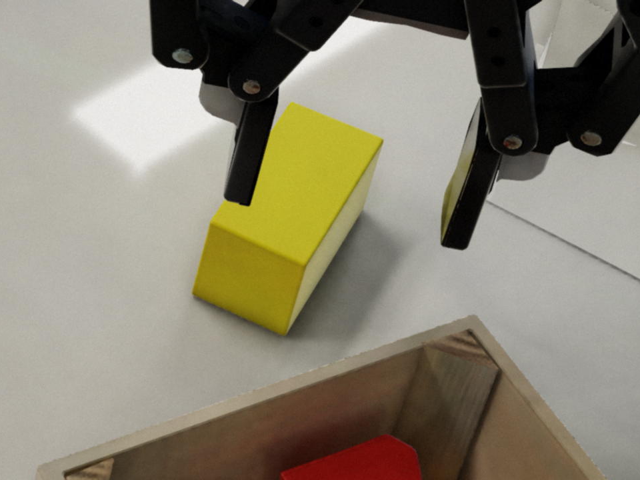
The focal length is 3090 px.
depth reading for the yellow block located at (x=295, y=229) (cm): 85.3
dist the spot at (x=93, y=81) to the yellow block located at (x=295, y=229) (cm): 10.1
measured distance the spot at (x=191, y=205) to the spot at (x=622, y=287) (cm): 12.9
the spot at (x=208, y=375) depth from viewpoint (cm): 84.8
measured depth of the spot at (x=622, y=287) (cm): 90.8
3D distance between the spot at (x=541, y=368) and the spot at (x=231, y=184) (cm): 13.5
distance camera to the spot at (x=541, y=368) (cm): 87.8
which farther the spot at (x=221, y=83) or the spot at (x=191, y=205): spot at (x=191, y=205)
